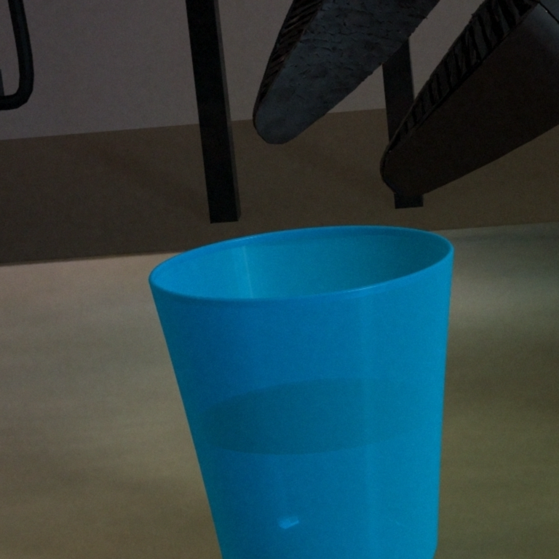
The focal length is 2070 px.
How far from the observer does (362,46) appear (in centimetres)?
58.0

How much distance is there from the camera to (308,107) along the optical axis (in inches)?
22.70

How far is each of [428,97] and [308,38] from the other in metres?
0.102

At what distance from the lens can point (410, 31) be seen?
584 mm

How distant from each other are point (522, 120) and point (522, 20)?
2.4 cm

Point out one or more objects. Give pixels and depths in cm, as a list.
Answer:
- blue plastic cup (323, 431): 50.8 cm

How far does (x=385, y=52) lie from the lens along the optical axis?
0.582m

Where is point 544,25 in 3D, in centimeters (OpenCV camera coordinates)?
(5.9, -5.6, 46.0)

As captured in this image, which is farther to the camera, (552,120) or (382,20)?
(382,20)

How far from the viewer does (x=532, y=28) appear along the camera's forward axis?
46.0 centimetres

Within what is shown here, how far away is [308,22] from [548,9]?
0.128 m

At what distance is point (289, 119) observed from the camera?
575mm

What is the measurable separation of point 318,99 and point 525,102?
0.390 ft

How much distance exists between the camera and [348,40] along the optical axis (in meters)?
0.578

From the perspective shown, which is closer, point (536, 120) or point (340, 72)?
point (536, 120)

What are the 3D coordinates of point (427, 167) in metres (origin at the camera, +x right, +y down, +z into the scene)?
(0.034, -0.026, 0.480)

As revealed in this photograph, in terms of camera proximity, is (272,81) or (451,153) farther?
(272,81)

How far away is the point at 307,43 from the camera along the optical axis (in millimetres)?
574
